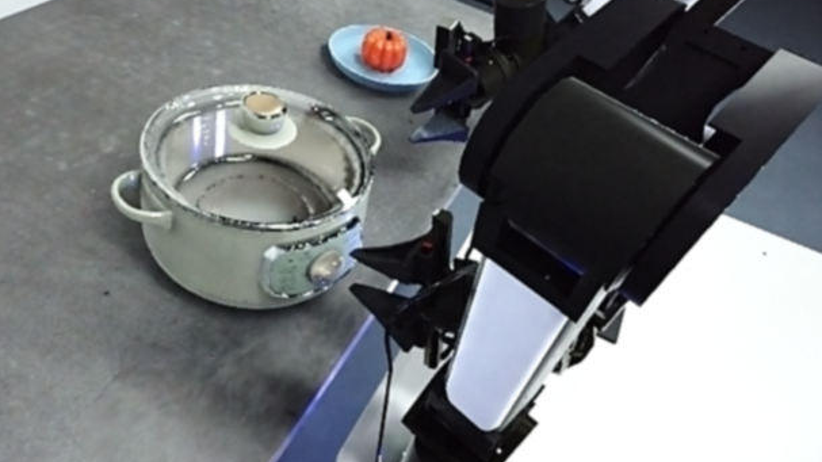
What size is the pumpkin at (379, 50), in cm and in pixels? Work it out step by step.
Actual span ≈ 7.9 cm
Opposite edges: (360, 50), (407, 50)
Apparent span = 407 - 360 = 47 px
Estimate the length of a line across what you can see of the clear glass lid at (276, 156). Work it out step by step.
Actual span ≈ 23.3 cm
Opposite edges: (141, 156), (373, 156)
Apparent span = 373 - 141 = 232 px
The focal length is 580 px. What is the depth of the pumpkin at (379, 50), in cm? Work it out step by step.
Depth = focal length * actual span / apparent span = 580 * 7.9 / 47 = 97.5 cm
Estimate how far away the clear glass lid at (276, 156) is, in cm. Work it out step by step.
Depth = focal length * actual span / apparent span = 580 * 23.3 / 232 = 58.2 cm
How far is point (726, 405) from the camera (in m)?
0.637
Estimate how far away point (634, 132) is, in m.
0.197
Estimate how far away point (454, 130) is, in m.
0.740
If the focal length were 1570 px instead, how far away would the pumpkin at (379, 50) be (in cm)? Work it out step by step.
Depth = focal length * actual span / apparent span = 1570 * 7.9 / 47 = 263.9 cm
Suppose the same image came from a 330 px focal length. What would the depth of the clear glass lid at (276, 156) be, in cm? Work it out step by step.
Depth = focal length * actual span / apparent span = 330 * 23.3 / 232 = 33.1 cm
